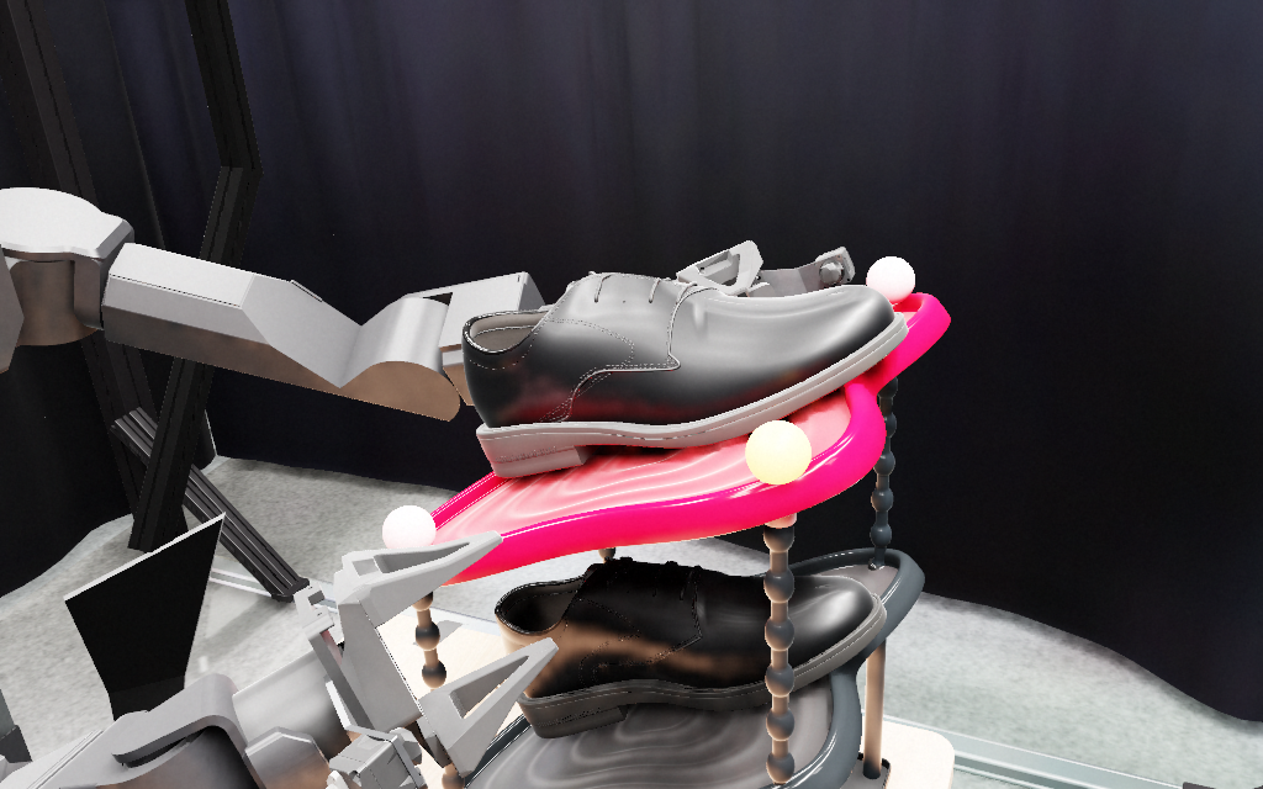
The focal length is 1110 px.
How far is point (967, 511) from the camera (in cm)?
207.7
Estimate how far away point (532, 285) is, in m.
1.082
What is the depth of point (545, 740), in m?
0.808
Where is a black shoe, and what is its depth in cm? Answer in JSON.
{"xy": [581, 370], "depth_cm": 65.9}
